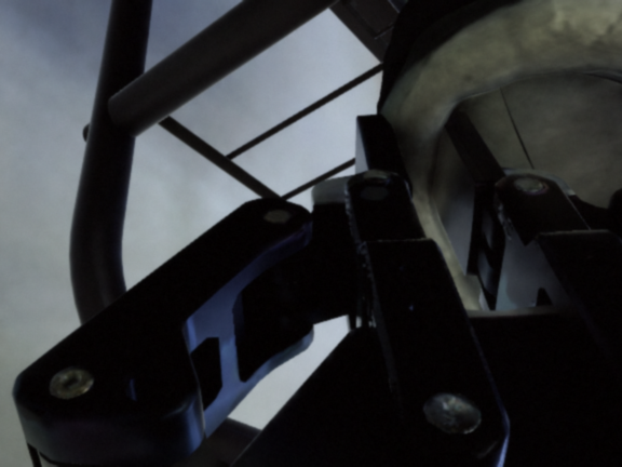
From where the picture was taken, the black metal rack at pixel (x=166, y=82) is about 8 inches away.
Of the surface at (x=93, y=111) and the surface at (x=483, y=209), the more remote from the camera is the surface at (x=93, y=111).
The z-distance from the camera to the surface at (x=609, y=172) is 8 inches.
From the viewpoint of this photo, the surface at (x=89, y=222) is 8 inches away.
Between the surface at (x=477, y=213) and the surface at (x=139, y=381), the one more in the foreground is the surface at (x=139, y=381).
